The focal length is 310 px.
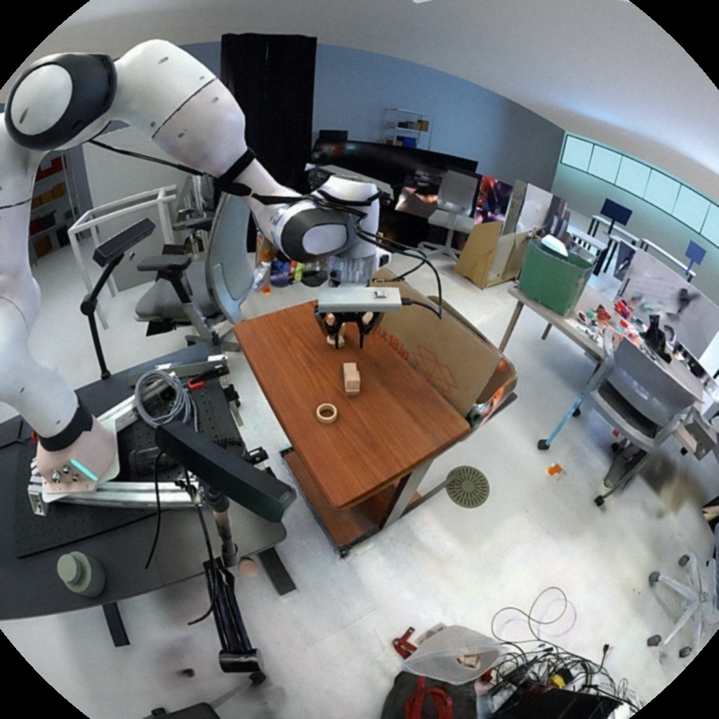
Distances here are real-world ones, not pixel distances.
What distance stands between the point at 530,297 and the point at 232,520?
64.17 inches

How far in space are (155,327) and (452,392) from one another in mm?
1311

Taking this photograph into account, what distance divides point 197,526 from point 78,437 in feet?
0.895

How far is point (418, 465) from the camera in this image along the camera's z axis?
568mm

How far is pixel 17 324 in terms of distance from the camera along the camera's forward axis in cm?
23.4

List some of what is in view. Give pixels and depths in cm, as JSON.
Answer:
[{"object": "green bin", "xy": [565, 284], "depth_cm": 127.6}, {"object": "coiled grey cable", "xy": [139, 407], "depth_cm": 55.4}, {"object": "grey chair", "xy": [637, 414], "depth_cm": 104.0}]

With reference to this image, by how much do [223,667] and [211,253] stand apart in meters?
1.211

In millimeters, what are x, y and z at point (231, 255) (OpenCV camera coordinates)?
(-526, -428, 1148)

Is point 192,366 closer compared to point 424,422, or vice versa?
point 424,422

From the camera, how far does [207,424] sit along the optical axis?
1.987 ft

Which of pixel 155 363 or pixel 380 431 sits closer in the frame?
pixel 380 431

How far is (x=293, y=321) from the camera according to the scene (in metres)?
0.862

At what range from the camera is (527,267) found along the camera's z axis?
1.416 m

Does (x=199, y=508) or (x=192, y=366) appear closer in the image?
(x=199, y=508)

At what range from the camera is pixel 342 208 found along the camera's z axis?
397 mm

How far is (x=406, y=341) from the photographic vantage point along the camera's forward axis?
2.555ft

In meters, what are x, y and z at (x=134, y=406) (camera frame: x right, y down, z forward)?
(-0.506, 0.107, 0.563)

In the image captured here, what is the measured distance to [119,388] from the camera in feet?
2.144
